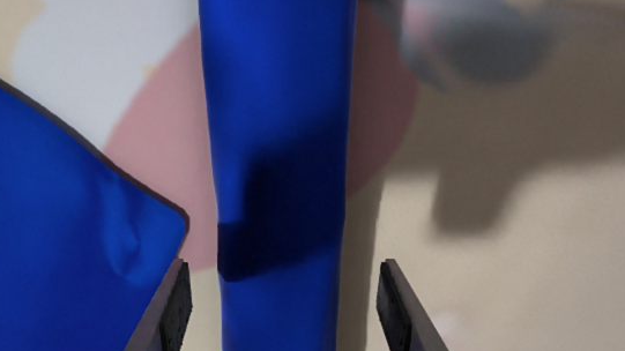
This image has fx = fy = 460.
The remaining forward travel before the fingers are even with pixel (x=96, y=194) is 3 centimeters.
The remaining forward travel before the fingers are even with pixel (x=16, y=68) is 3 centimeters.
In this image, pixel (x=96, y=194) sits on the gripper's left.
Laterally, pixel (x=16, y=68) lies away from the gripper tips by 11 centimeters to the left.
